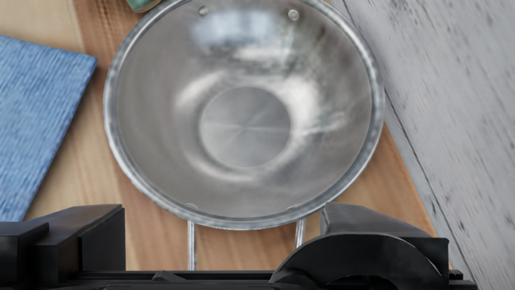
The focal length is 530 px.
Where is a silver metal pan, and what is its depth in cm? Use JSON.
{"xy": [195, 88], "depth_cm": 21.6}
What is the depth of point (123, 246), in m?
0.140
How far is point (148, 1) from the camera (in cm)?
22.0
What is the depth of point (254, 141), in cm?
21.0
